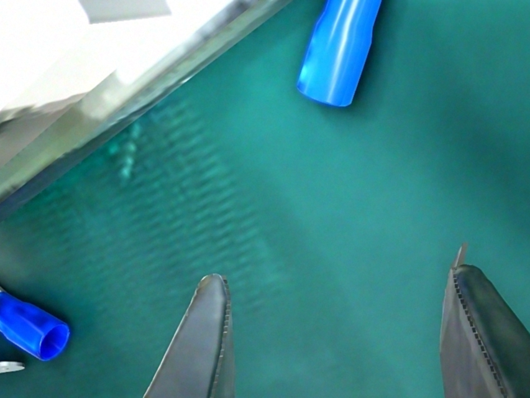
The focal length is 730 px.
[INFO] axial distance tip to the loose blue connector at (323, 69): 0.055 meters
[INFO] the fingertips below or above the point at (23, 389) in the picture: above
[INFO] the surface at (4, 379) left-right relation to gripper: left
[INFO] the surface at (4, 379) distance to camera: 0.241 meters
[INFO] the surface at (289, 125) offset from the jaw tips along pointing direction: 0.064 meters
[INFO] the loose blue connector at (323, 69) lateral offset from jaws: 0.001 meters to the left
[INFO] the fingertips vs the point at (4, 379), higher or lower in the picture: higher
